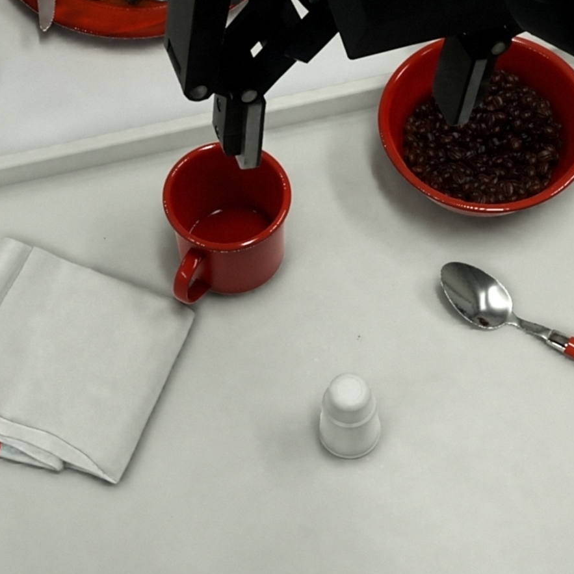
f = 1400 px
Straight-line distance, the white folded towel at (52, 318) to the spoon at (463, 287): 31 cm.
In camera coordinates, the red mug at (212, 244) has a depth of 98 cm.
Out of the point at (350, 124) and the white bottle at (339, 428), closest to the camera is the white bottle at (339, 428).
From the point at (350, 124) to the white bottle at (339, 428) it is 29 cm.
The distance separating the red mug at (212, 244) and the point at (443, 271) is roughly 18 cm.
